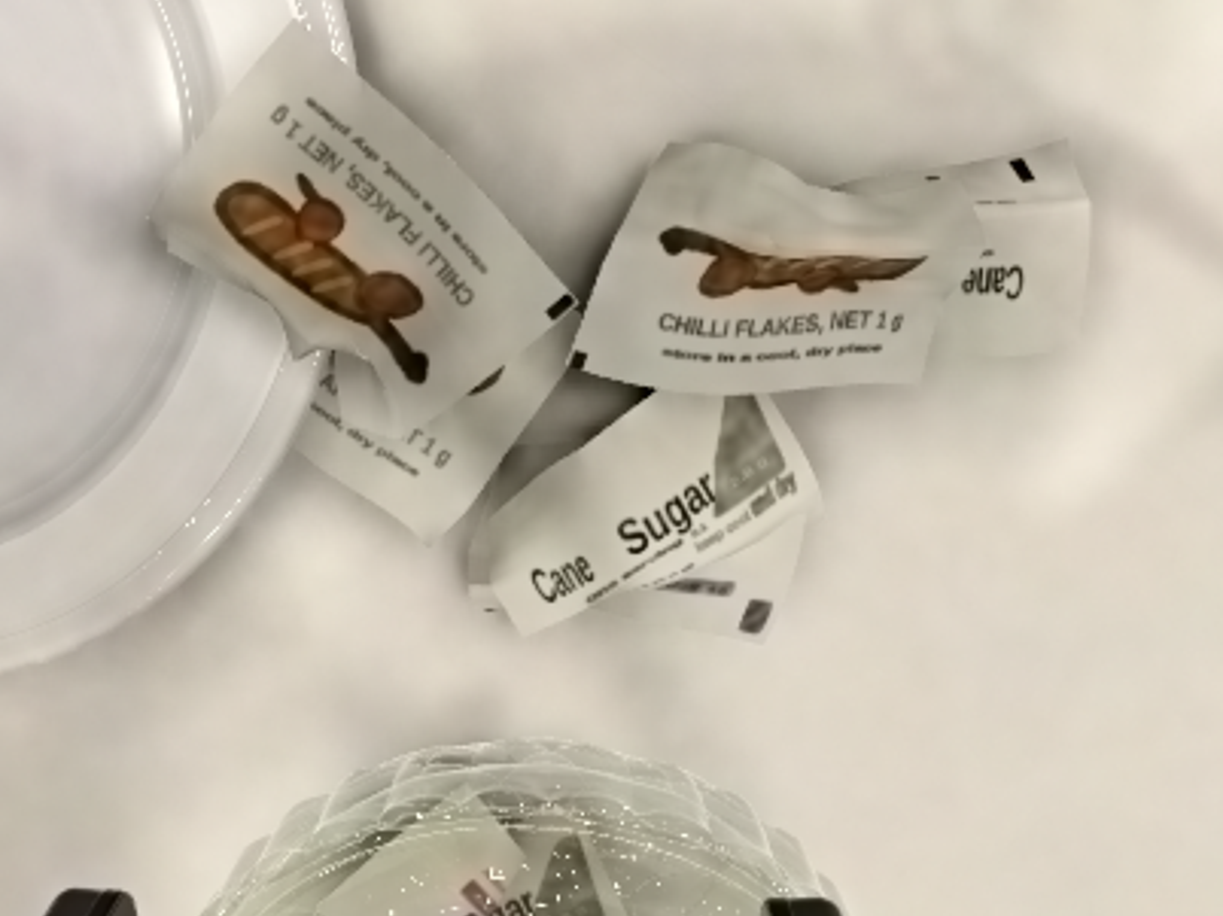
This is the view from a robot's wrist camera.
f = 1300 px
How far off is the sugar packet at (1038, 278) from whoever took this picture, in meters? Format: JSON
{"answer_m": 0.212}
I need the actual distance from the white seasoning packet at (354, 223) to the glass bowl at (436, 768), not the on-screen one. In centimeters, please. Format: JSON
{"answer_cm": 8.6}
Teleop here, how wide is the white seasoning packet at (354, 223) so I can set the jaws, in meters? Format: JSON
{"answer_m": 0.037}
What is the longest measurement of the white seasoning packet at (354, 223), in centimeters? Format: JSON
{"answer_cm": 6.2}
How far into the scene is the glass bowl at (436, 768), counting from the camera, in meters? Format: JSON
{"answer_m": 0.190}
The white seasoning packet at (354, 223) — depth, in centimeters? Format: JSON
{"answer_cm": 20.5}
